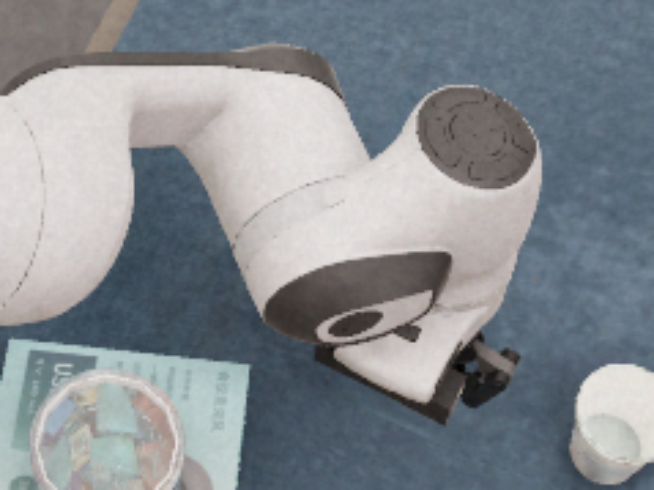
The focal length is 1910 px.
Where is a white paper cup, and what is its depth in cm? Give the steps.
Pixel: (628, 439)
Edges: (623, 364), (623, 481)
Apparent span = 481 - 364 = 117 px
Actual span ≈ 8.6 cm
Depth = focal length × actual span / apparent span = 1910 × 8.6 / 117 = 140.4 cm
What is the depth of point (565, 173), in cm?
156.7
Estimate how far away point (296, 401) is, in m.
1.454
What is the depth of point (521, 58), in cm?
162.8
